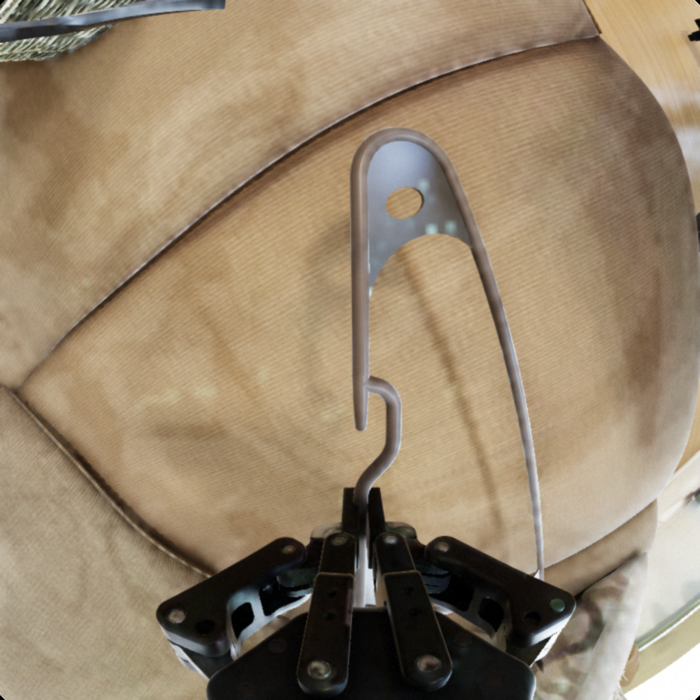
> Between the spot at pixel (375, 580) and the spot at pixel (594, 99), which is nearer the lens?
spot at pixel (375, 580)
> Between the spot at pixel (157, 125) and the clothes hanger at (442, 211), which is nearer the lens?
clothes hanger at (442, 211)
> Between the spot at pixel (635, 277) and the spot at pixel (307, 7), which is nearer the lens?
spot at pixel (307, 7)
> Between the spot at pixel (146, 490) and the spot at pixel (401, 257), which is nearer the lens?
spot at pixel (401, 257)
